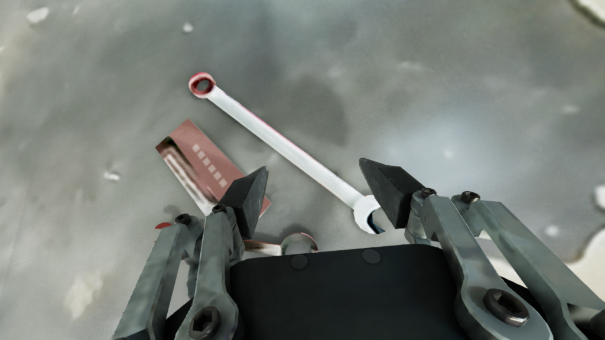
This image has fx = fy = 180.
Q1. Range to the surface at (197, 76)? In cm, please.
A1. 16.8 centimeters from the camera.

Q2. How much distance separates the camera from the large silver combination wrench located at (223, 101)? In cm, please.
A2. About 16.5 centimeters from the camera.

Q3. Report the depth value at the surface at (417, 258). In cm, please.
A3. Around 4.7 centimeters.

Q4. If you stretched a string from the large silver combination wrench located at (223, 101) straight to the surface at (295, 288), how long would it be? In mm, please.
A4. 168 millimeters or so.

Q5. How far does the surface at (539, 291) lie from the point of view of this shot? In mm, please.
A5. Estimated at 35 millimeters.

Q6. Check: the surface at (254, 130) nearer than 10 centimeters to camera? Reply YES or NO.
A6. NO

